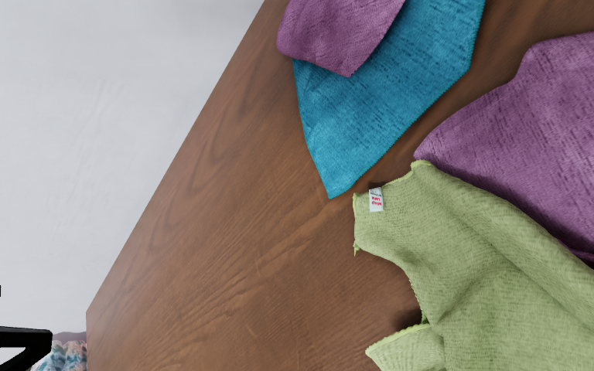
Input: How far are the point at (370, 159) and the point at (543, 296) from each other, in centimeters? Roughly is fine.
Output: 19 cm
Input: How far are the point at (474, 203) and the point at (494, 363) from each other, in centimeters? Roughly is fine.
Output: 11 cm
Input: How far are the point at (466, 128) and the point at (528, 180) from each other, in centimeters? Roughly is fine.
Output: 7 cm
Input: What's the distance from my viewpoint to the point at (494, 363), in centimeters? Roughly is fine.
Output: 29 cm
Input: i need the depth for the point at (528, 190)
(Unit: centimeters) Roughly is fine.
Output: 27 cm
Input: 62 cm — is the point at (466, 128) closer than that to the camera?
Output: Yes
